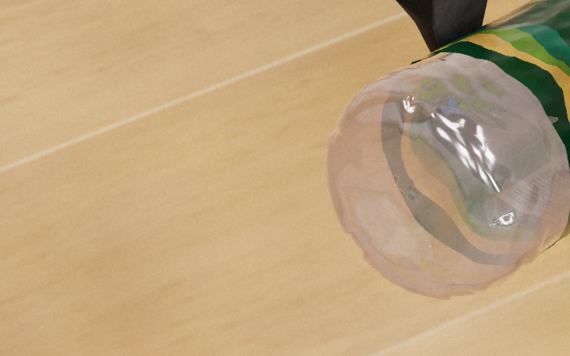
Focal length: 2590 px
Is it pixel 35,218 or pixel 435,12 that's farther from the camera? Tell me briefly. Pixel 35,218 is the farther one.
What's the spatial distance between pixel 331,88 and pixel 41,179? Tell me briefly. I'd say 113 millimetres.
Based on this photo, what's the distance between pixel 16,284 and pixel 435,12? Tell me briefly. About 337 millimetres, straight-line.
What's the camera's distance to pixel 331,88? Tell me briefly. I'd say 960 millimetres.
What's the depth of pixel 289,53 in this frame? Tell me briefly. Approximately 973 millimetres.
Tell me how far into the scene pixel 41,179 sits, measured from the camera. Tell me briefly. Pixel 41,179 sits about 933 millimetres away.
